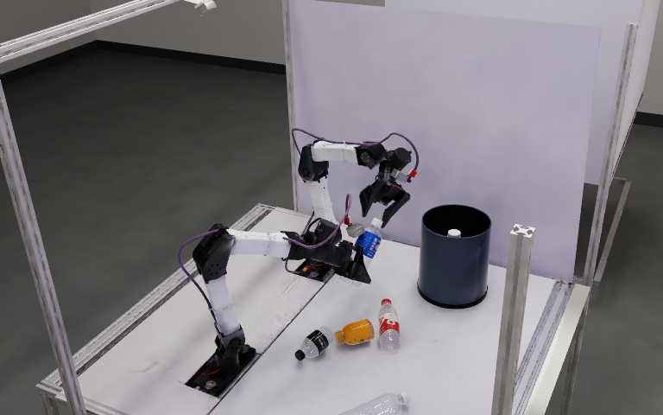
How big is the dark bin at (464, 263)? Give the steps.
Actual size: about 34.7 cm
Edge pixels: (451, 308), (457, 204)
Size in the image = sqrt((457 - 451)^2 + (308 - 204)^2) = 104 px
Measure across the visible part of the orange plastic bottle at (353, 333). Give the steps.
Actual size: about 10.2 cm
Edge pixels: (341, 337), (373, 327)
Size in the image = sqrt((373 - 341)^2 + (337 - 327)^2) = 34 px
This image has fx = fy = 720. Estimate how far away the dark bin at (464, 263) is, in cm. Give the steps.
Depth = focal length * actual size / size in the image = 720 * 34.7 / 104 = 240.2 cm
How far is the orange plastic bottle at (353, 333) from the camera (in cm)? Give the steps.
Depth = focal length * actual size / size in the image = 720 * 10.2 / 34 = 216.0 cm
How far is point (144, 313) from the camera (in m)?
2.331
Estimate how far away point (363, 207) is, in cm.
214.1
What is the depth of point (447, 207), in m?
2.384
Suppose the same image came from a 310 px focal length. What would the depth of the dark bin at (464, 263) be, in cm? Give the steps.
Depth = focal length * actual size / size in the image = 310 * 34.7 / 104 = 103.4 cm
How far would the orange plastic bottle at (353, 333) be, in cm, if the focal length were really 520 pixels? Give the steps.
Depth = focal length * actual size / size in the image = 520 * 10.2 / 34 = 156.0 cm
